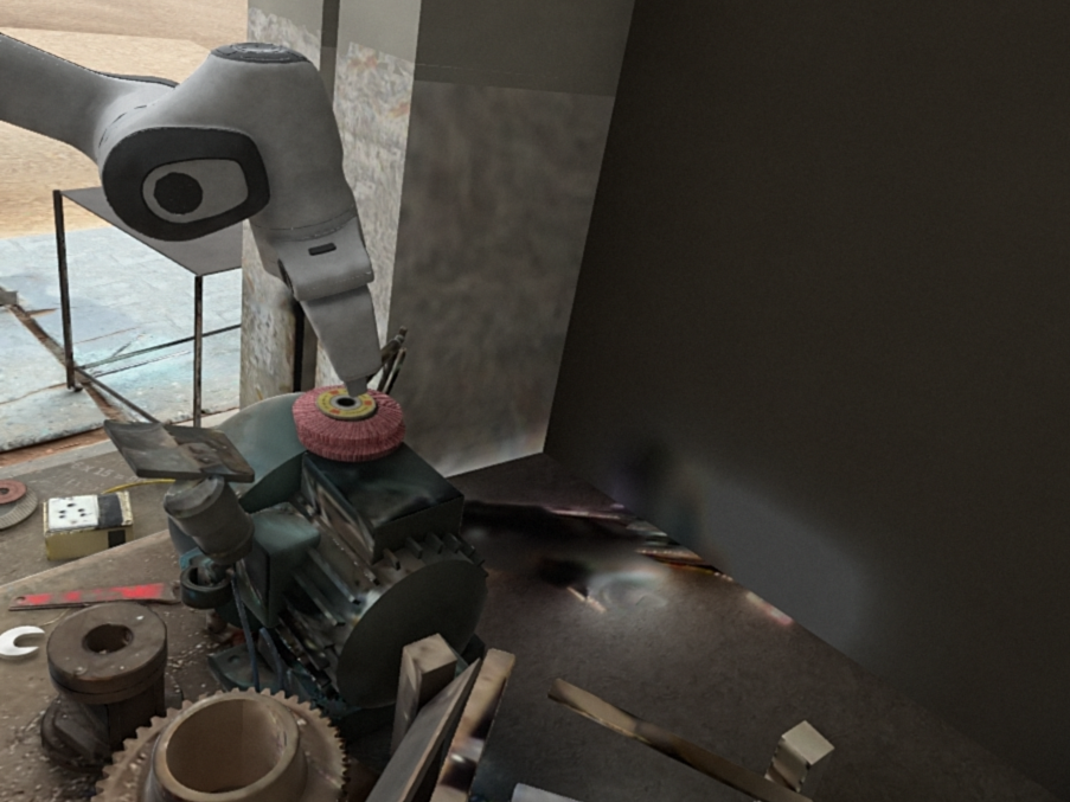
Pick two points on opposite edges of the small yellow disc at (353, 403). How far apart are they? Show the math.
Actual size ≈ 5.5 cm
Opposite edges: (316, 403), (375, 403)
Size in pixels = 375 − 316 = 59 px
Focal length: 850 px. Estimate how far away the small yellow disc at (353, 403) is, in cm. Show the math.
Distance = focal length × actual size / size in pixels = 850 × 5.5 / 59 = 79.2 cm
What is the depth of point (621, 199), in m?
1.11
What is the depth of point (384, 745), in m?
0.80
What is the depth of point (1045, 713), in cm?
90.2
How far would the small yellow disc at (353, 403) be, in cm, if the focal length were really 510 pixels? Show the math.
Distance = focal length × actual size / size in pixels = 510 × 5.5 / 59 = 47.5 cm
